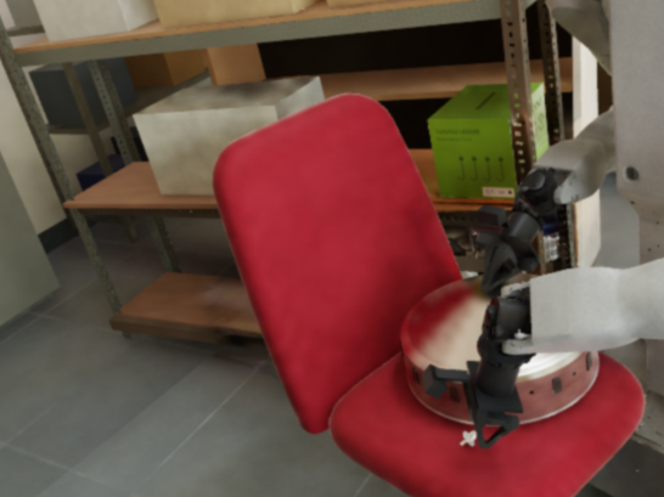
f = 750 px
Of the green carton @ (455, 136) and point (162, 322), the one sitting further away is point (162, 322).
Along the camera's viewing axis, the red swivel chair @ (325, 231) is 4.6 feet out.
From the lens, point (229, 39) is about 5.9 feet away.
Taking depth into account, the green carton @ (455, 136) and the red swivel chair @ (325, 231) are 1.4 feet apart.
